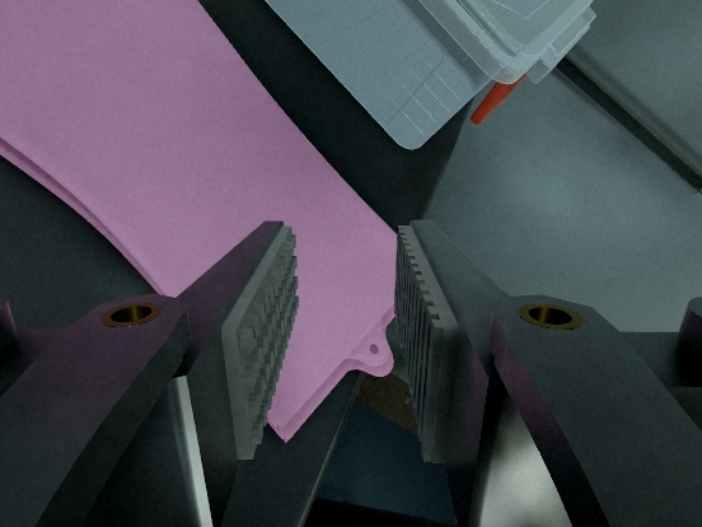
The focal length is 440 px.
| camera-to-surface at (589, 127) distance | 50 cm |
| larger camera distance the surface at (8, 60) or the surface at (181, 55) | The surface at (181, 55) |
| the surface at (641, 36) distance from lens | 41 cm |
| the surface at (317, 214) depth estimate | 24 cm |
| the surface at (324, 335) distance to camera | 22 cm |
